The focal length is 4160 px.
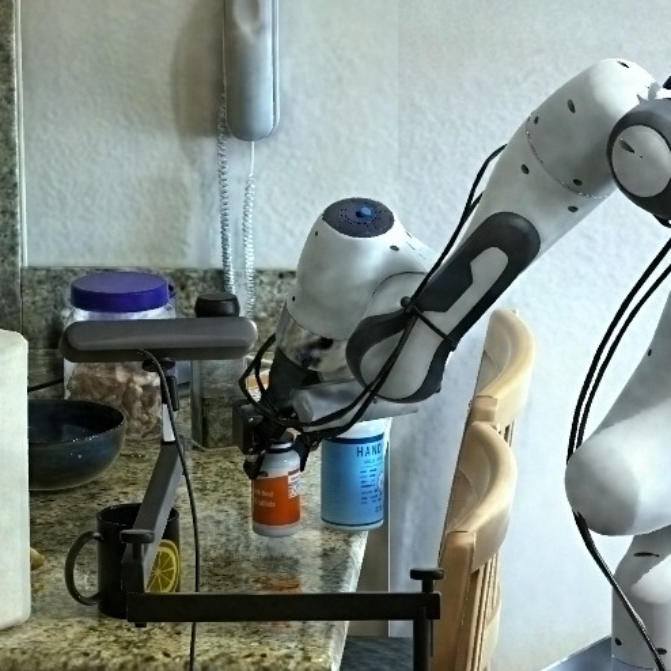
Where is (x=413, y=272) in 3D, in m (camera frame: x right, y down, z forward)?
(0.078, -0.063, 4.149)

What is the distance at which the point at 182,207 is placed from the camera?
5.161m

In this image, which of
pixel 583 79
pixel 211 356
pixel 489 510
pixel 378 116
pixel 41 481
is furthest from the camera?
pixel 378 116

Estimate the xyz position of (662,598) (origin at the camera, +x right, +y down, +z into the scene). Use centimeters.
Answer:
(31.6, 25.4, 401.7)

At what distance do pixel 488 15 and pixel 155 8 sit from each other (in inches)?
16.06

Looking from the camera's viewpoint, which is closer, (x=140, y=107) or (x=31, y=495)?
(x=31, y=495)

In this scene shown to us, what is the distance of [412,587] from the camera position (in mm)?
5264

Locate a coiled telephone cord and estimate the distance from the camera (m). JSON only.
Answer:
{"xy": [223, 196], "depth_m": 5.117}

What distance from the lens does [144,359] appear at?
370.2cm

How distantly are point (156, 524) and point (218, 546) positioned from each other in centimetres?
89.3

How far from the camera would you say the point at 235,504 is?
4532mm

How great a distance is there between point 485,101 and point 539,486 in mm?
497

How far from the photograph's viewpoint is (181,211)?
5.163 meters

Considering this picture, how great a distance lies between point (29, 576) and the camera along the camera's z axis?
414.2 centimetres

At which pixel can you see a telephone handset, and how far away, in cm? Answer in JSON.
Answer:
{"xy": [256, 37], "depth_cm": 503.7}

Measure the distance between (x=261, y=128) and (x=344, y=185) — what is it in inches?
5.42

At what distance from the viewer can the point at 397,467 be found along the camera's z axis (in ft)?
17.148

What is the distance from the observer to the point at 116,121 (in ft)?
16.864

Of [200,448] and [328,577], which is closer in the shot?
[328,577]
